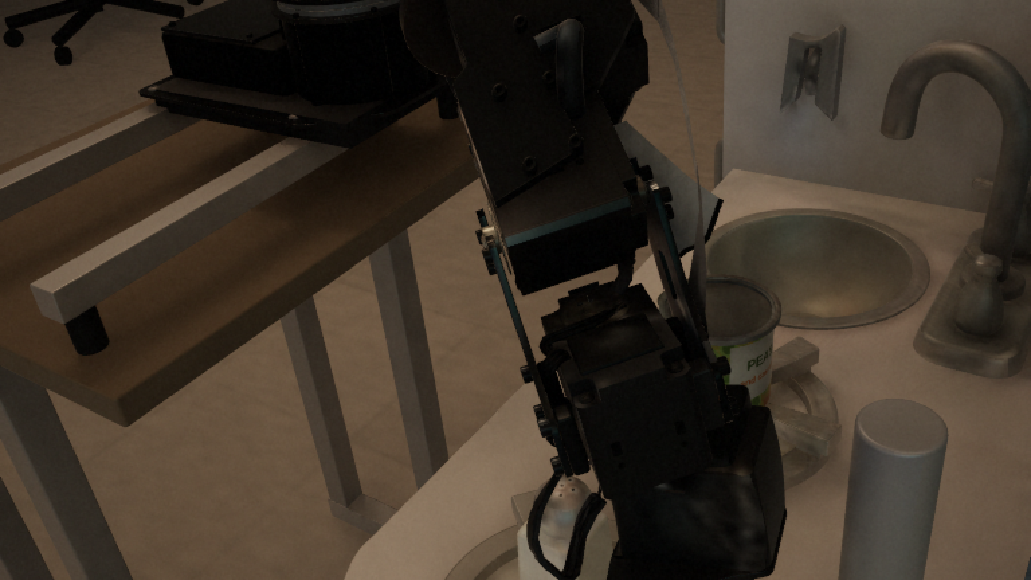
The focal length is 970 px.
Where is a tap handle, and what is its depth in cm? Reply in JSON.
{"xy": [971, 314], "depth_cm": 58.1}
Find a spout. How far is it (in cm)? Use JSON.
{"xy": [1018, 98], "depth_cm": 56.0}
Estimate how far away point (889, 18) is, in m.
0.70
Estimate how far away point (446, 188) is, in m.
0.68
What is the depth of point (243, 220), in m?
0.65
